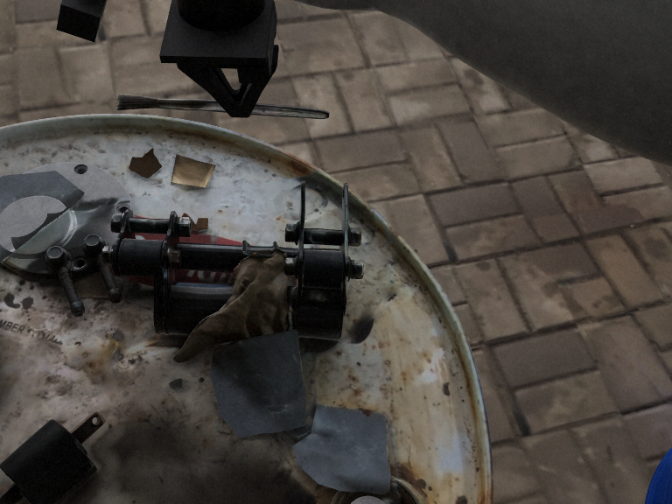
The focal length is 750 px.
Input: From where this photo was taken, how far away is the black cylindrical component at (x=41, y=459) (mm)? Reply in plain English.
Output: The black cylindrical component at (x=41, y=459) sits 501mm from the camera.
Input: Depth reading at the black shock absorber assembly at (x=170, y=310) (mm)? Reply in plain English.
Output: In this image, the depth of the black shock absorber assembly at (x=170, y=310) is roughly 568mm.
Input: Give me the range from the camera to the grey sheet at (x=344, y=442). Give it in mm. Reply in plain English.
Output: The photo places the grey sheet at (x=344, y=442) at a depth of 553mm.
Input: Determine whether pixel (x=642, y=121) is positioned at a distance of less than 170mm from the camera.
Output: no
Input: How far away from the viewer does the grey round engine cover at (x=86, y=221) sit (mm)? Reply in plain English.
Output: In this image, the depth of the grey round engine cover at (x=86, y=221) is roughly 641mm.
